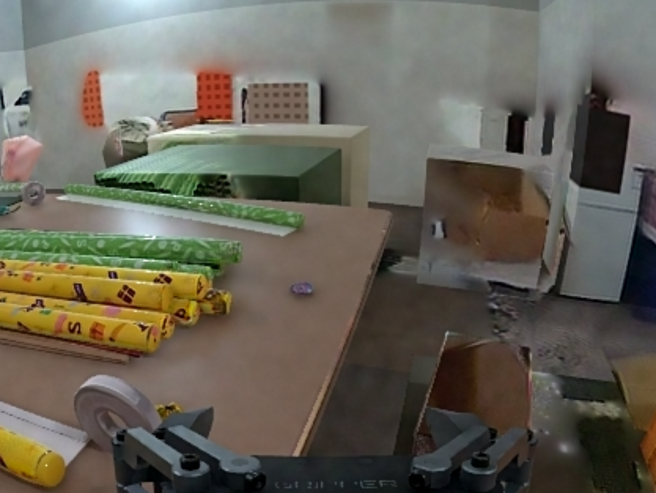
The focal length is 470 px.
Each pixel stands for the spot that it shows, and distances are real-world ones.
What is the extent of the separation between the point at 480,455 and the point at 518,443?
26 mm

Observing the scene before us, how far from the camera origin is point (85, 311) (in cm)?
46.3

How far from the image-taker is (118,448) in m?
0.133

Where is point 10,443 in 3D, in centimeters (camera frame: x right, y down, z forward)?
(-22.7, 13.8, 26.2)

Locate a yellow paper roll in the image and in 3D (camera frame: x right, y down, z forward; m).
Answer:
(36, 465), at (-0.197, 0.147, 0.253)

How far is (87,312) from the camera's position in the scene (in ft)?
1.517

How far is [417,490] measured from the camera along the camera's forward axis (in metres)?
0.111

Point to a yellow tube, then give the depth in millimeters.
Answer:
(74,289), 473 millimeters

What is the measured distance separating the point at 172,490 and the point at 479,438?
0.306 feet

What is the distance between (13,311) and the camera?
44.8 centimetres

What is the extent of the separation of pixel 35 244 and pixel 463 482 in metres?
0.679

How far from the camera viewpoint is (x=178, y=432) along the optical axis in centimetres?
13.2

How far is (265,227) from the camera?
803 mm

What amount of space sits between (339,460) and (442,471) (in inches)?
1.34

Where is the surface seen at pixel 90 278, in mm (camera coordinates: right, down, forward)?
(-265, 31, 482)

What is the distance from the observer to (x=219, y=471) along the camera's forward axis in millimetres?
115

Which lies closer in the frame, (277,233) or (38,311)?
(38,311)

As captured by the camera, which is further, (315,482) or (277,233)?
(277,233)
